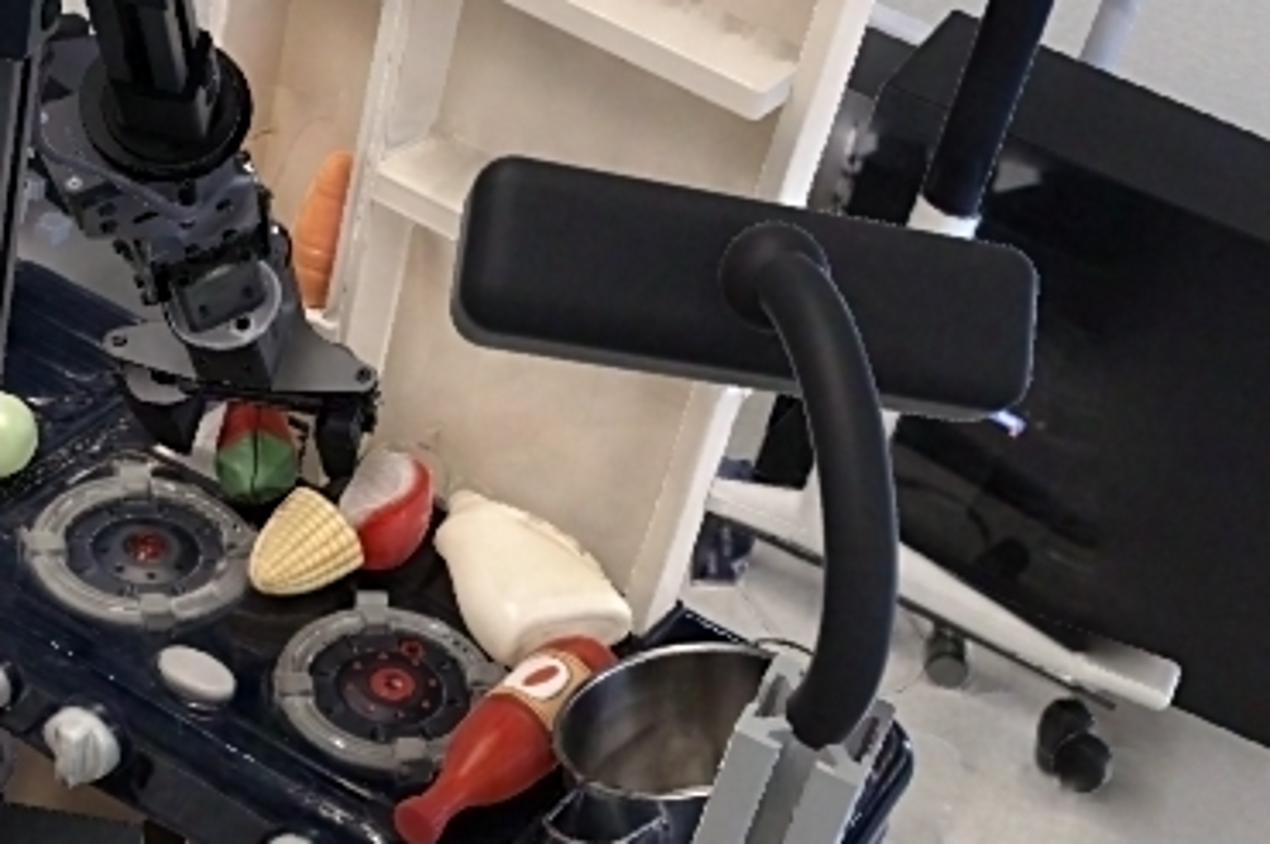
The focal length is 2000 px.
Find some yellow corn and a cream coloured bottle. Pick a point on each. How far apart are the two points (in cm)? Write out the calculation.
Yellow corn: pixel (310, 523), depth: about 73.8 cm
Cream coloured bottle: pixel (520, 557), depth: about 74.4 cm
Difference in the image plane: about 7.8 cm
Depth difference = 74.4 - 73.8 = 0.6 cm
Distance = sqrt(difference in the image plane^2 + depth difference^2) = sqrt(7.8^2 + 0.6^2) = 7.8 cm
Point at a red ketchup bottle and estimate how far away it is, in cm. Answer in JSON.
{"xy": [482, 770], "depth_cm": 67.8}
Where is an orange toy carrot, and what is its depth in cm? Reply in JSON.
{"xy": [327, 193], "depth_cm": 74.7}
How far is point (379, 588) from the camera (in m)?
0.773
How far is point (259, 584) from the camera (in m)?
0.733
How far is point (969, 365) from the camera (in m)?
0.319
